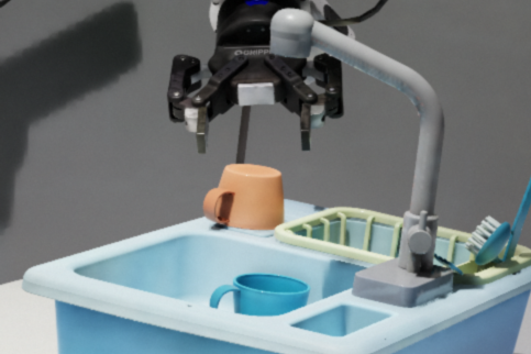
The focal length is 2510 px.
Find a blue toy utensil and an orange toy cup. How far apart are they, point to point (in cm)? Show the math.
Blue toy utensil: at (490, 231), depth ≈ 192.8 cm
Orange toy cup: at (251, 202), depth ≈ 196.5 cm
Gap in the image plane ≈ 18.7 cm
Depth gap = 196.5 − 192.8 = 3.7 cm
Total distance = √(gap in the image plane² + depth gap²) = √(18.7² + 3.7²) = 19.1 cm
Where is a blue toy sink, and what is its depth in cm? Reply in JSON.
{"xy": [155, 285], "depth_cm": 191.4}
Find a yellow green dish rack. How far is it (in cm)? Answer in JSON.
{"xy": [375, 258], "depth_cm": 191.0}
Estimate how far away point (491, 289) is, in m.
1.88
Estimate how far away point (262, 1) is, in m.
2.11
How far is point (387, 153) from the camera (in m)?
2.68
